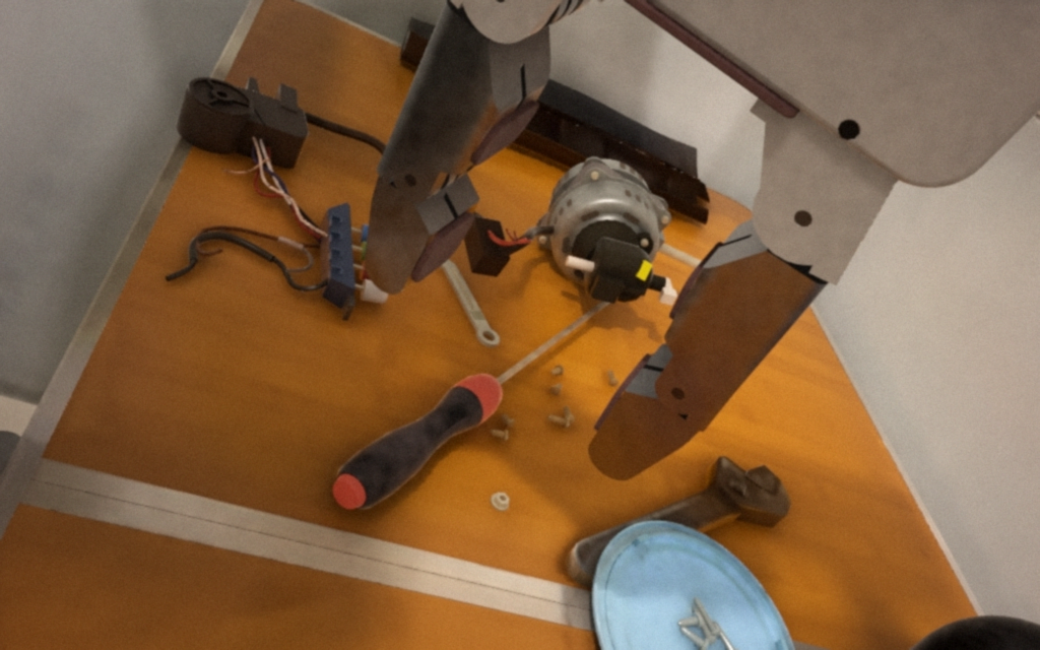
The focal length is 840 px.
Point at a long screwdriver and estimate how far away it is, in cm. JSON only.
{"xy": [366, 485], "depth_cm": 37.4}
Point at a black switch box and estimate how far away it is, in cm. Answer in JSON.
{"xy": [216, 121], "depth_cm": 52.9}
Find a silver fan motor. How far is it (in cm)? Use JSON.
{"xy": [585, 215], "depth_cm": 60.7}
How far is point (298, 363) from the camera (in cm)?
44.4
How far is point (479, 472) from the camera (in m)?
0.449
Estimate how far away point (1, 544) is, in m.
0.306
